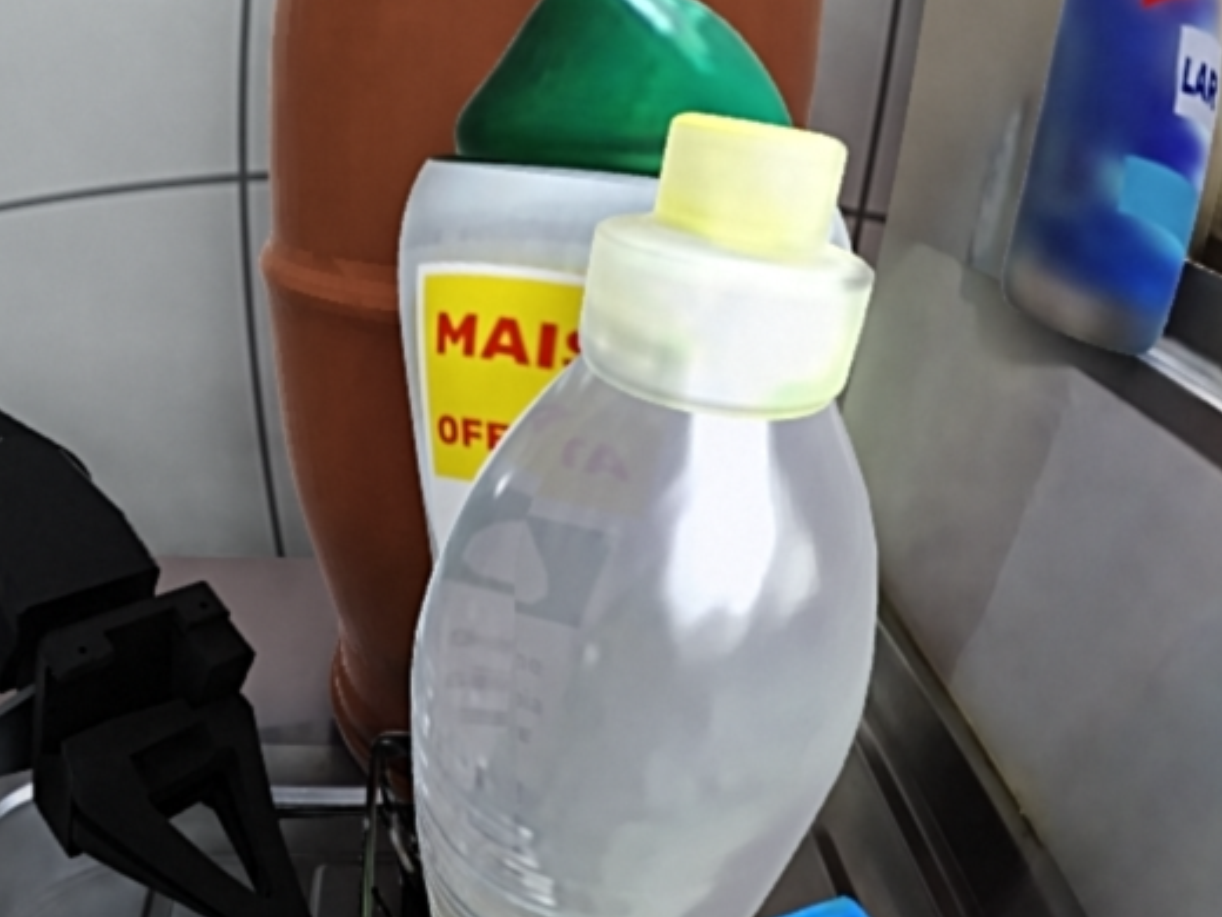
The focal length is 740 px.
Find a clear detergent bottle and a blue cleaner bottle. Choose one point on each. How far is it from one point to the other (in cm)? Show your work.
Clear detergent bottle: at (645, 600), depth: about 6.0 cm
Blue cleaner bottle: at (1096, 154), depth: about 18.1 cm
Gap across the image: about 19.4 cm
Depth gap = 18.1 - 6.0 = 12.1 cm
Straight-line distance = sqrt(gap across the image^2 + depth gap^2) = sqrt(19.4^2 + 12.1^2) = 22.9 cm
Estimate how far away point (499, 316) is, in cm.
9.2
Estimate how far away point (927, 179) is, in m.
0.34
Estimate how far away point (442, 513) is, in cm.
11.6
